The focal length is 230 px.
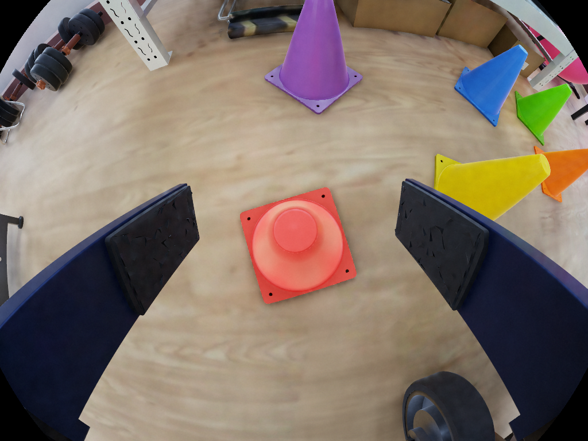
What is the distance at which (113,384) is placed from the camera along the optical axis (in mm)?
261

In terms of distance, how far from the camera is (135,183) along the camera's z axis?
1.054 ft

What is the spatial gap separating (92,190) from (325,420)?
0.590 meters

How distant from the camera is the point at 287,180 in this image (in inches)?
12.36

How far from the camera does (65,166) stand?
1.111 feet

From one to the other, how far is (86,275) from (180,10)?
0.817 meters

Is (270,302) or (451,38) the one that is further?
(451,38)

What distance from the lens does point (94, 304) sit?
35 millimetres

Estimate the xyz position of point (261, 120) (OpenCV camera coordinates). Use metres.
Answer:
(-0.051, -0.158, 0.331)

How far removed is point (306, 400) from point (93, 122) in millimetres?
715

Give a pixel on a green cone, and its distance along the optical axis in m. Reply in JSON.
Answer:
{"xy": [525, 112], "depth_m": 0.316}

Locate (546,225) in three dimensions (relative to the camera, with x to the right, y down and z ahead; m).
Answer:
(0.593, 0.011, 0.289)

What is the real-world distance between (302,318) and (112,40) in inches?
39.38

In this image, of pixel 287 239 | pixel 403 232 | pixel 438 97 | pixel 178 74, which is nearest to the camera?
pixel 403 232

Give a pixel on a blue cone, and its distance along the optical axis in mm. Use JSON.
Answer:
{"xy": [498, 70], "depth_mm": 241}

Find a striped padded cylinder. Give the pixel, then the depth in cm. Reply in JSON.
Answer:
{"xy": [270, 24], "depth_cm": 34.3}

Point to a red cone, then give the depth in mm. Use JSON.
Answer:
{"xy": [285, 231], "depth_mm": 127}

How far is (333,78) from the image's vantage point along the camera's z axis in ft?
0.976

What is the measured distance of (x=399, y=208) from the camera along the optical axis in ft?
0.288

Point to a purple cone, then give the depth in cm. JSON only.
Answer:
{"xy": [322, 70], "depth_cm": 27.9}

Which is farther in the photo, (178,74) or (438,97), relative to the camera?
(178,74)

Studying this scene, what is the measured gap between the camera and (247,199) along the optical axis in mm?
311
